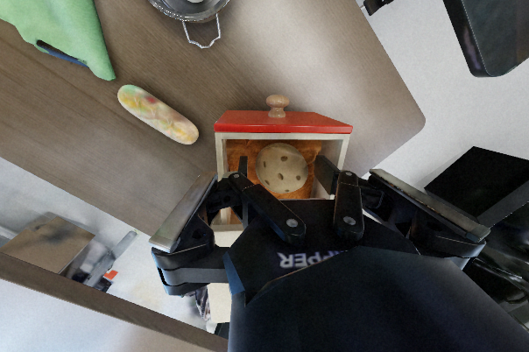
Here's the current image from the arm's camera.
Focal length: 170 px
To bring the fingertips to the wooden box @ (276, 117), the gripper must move 0 cm left, 4 cm up and 1 cm forward.
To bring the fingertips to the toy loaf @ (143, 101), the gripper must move 15 cm left, 6 cm up and 5 cm forward.
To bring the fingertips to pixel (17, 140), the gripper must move 34 cm left, 1 cm up and 7 cm forward.
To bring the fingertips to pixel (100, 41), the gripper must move 19 cm left, 12 cm up and 7 cm forward.
